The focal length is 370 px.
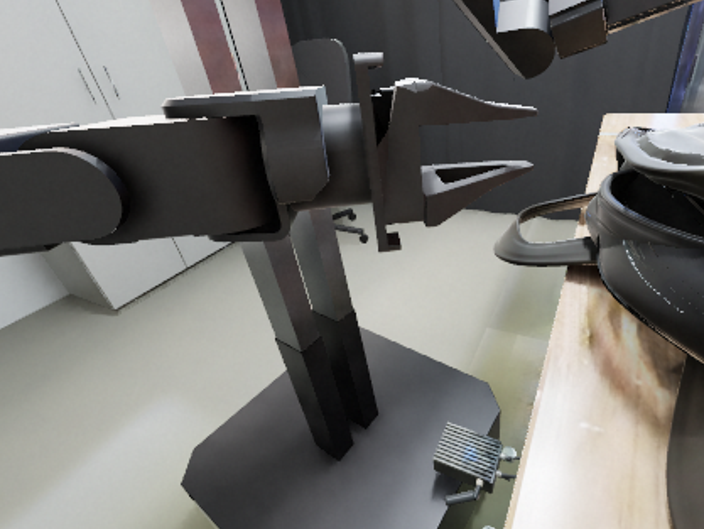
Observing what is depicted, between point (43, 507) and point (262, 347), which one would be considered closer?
point (43, 507)

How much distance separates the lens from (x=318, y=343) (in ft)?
2.392

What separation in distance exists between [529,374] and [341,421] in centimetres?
76.5

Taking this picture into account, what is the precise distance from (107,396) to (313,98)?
1799 mm

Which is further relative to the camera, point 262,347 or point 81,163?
point 262,347

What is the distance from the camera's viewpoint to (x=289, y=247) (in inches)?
24.61

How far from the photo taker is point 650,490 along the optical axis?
0.168 metres

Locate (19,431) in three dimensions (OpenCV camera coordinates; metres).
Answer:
(-1.142, 0.590, 1.573)

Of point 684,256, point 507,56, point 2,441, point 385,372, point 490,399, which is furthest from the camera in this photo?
point 2,441

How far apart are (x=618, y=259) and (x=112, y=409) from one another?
69.89 inches

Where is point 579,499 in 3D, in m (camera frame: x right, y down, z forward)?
(0.120, 0.123, 0.175)

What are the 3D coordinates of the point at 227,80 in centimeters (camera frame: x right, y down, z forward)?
(-14.8, -23.3, 49.2)

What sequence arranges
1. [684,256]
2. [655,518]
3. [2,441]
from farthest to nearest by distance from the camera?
[2,441]
[684,256]
[655,518]

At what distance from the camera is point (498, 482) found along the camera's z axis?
975 millimetres

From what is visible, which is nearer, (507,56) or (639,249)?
(639,249)

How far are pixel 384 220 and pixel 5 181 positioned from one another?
0.171m

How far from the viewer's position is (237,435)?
39.98 inches

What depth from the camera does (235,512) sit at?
85.0cm

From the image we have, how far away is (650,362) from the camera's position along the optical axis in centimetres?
22.7

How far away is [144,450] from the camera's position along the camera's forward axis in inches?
53.88

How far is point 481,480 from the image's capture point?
2.197 feet

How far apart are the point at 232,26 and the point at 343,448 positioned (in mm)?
846

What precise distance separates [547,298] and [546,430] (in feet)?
5.074
